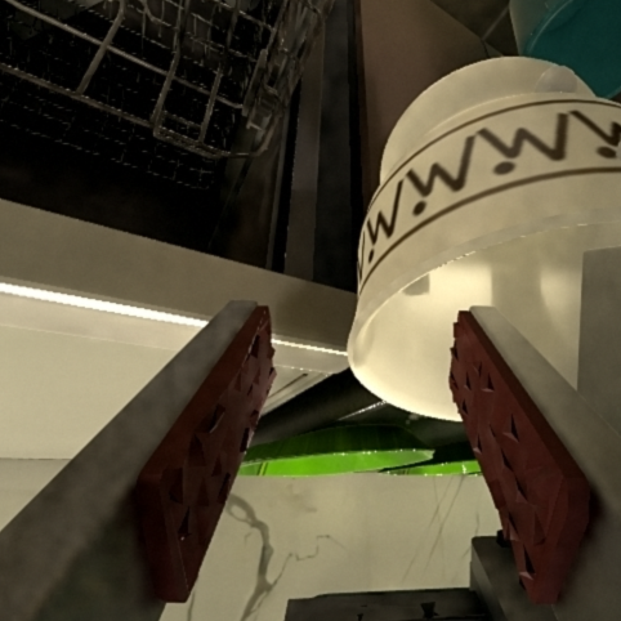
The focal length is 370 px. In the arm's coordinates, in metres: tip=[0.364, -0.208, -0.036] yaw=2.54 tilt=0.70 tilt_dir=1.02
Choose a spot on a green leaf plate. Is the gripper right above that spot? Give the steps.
Green leaf plate: at (326, 450)
Going straight down, the gripper lands at: (359, 253)
Gap right in the image ≈ -0.021 m
Gap up in the image ≈ -0.220 m
Image right, in the arm's axes = (cos(yaw), sin(yaw)) = (cos(2.54), sin(2.54)) = (-0.824, 0.566)
Image up, in the arm's axes = (-sin(yaw), cos(yaw)) = (-0.566, -0.824)
Move = gap right × image right + gap up × image up = -0.021 × (-0.824, 0.566) + (-0.220) × (-0.566, -0.824) = (0.142, 0.169) m
Target = tip + move = (0.364, -0.208) + (0.142, 0.169) = (0.506, -0.039) m
Distance to move = √(0.142² + 0.169²) = 0.221 m
Lined up (within 0.02 m)? 0.221 ≥ 0.02, so no
